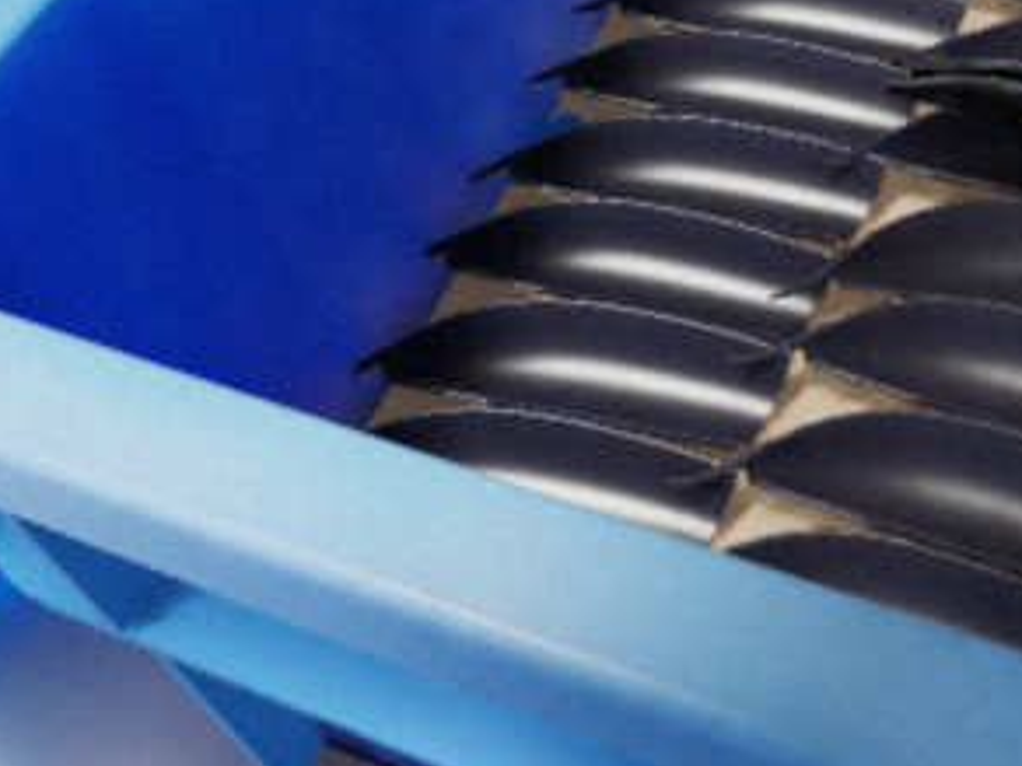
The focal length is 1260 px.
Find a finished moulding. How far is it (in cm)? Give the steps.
Pixel: (743, 64)
Edges: (588, 55), (916, 109)
Span in pixels = √((916 − 588)² + (109 − 55)²) = 332 px
True span ≈ 9.7 cm
Distance from the camera = focal length × true span ÷ span in pixels = 1260 × 9.7 ÷ 332 = 36.8 cm
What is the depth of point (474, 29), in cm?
32.7
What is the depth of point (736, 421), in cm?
31.5
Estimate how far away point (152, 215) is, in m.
0.230
